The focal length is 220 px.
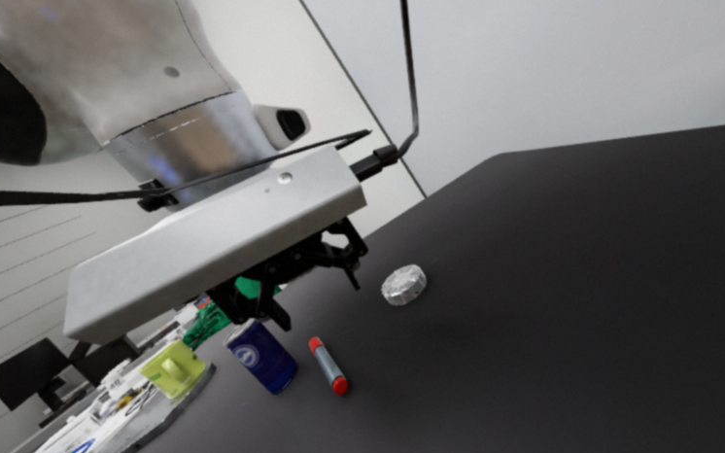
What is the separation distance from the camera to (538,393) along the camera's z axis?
0.146 m

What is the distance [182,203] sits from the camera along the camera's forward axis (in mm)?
131

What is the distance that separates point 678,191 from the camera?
20.7cm

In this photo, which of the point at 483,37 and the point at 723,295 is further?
the point at 483,37

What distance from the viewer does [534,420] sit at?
0.137 meters

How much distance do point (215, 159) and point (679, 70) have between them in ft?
3.475

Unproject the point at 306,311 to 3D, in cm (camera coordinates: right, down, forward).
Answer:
(-13.2, 20.2, 51.8)

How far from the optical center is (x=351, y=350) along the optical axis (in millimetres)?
298

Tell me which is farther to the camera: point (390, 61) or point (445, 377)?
point (390, 61)

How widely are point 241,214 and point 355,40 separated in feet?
3.923

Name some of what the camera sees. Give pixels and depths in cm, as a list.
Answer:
- marker [329,373]: 25.7 cm
- yellow-green mug [175,366]: 47.5 cm
- dark blue can [258,346]: 30.7 cm
- silver metal plate [155,419]: 46.2 cm

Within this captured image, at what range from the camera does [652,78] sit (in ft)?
1.916

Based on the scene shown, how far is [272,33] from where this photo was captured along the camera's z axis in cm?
119.2

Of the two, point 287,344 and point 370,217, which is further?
point 370,217

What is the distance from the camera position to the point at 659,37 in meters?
0.546

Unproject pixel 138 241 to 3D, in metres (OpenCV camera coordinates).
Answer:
(-0.103, 0.007, 0.099)

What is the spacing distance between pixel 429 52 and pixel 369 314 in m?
0.978

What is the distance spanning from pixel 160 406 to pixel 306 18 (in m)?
1.527
